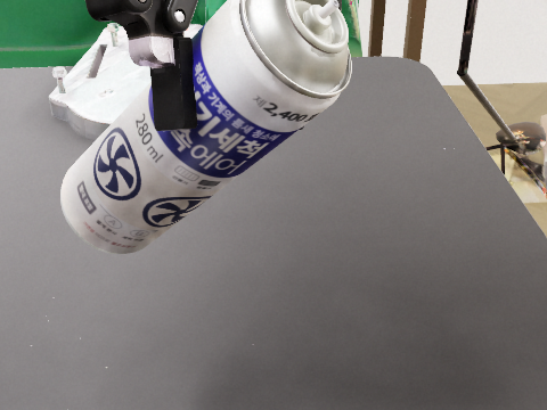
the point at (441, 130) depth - 0.749 m
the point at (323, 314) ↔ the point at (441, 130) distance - 0.314 m
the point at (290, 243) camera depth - 0.585 m
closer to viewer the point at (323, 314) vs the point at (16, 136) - the point at (323, 314)
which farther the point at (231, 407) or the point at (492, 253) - the point at (492, 253)
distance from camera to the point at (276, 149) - 0.715 m
